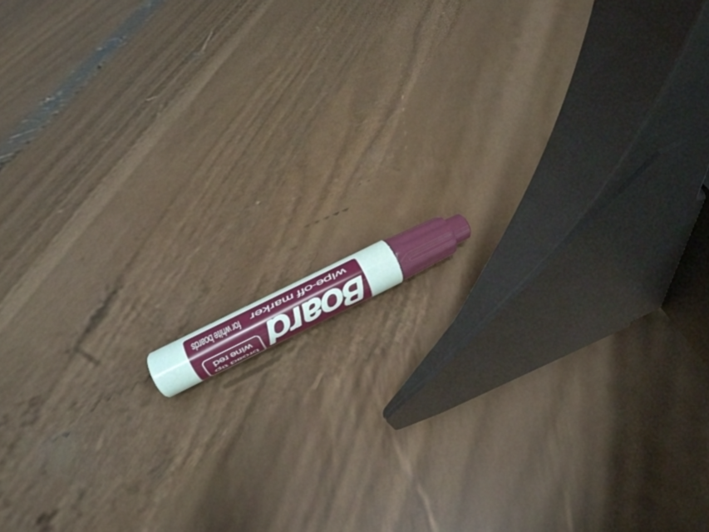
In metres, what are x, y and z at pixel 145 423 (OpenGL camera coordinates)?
(-0.072, -0.055, -0.166)

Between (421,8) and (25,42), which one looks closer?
(421,8)

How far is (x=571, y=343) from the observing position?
0.419 ft

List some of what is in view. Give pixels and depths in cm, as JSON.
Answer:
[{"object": "dark red marker", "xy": [322, 286], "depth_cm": 16.7}]

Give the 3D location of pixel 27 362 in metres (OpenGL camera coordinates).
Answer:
(-0.128, -0.038, -0.186)

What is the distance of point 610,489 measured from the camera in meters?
0.138

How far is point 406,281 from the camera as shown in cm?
18.5

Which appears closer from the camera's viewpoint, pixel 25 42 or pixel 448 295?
pixel 448 295

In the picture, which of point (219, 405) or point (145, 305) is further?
point (145, 305)

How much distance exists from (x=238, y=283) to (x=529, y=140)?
14.2cm

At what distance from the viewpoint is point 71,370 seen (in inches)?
7.13

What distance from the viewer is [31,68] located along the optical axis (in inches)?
12.25

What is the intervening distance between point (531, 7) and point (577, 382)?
221 mm

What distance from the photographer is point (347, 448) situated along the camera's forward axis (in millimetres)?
153

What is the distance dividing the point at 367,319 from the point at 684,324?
0.312ft

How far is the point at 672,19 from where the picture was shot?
6.3 centimetres

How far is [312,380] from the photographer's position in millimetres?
167

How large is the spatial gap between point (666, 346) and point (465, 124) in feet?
0.414
